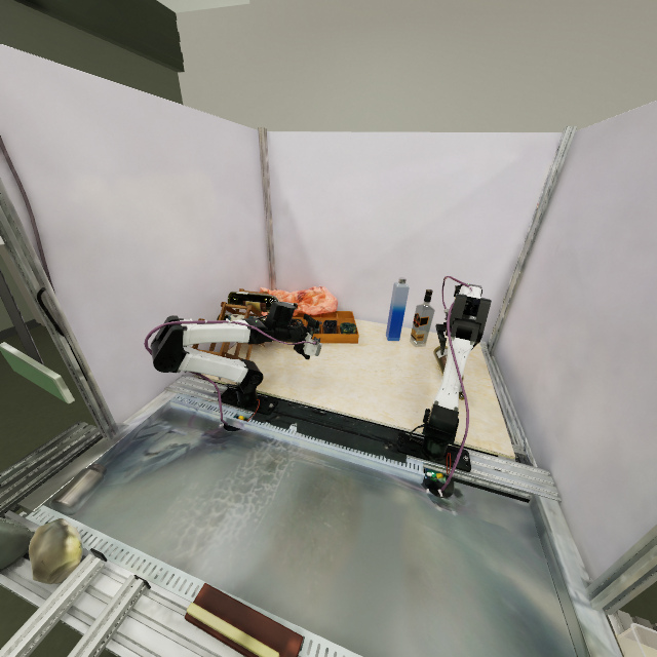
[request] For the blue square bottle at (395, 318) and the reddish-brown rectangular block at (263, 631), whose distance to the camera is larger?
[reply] The blue square bottle
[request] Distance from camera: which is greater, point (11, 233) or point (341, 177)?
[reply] Point (341, 177)
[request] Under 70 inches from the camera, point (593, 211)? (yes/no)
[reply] Yes
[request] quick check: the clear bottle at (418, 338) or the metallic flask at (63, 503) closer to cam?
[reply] The metallic flask
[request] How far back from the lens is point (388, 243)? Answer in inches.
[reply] 52.9 inches
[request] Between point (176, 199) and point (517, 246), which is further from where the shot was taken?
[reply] Point (517, 246)
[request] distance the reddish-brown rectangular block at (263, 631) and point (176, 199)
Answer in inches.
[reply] 43.5 inches
